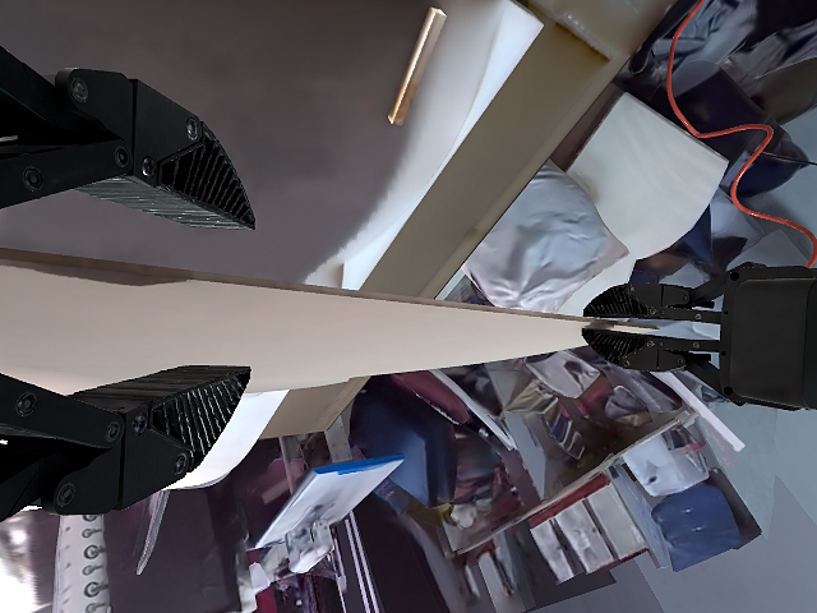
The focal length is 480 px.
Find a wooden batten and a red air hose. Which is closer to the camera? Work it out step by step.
Wooden batten: pixel (411, 86), depth: about 67.8 cm
Red air hose: pixel (799, 227), depth: about 87.0 cm
Compare the depths: 67.8 < 87.0
Closer to the camera: wooden batten
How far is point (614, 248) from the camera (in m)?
1.713
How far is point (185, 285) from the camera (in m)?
0.200
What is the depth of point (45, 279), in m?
0.179
